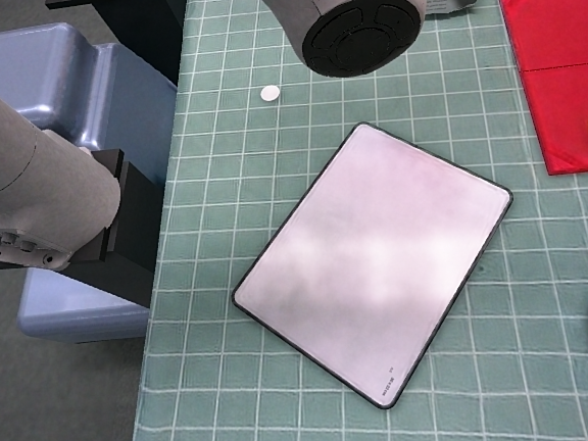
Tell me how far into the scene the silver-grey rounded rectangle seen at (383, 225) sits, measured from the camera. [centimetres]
About 53.0 cm.
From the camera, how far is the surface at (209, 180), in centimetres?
About 61.2 cm.
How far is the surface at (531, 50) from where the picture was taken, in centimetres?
About 58.6 cm.
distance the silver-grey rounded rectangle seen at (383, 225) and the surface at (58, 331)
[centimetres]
About 91.9 cm.
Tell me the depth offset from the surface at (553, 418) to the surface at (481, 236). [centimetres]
About 8.0 cm.
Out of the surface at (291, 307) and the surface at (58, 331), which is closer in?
The surface at (291, 307).
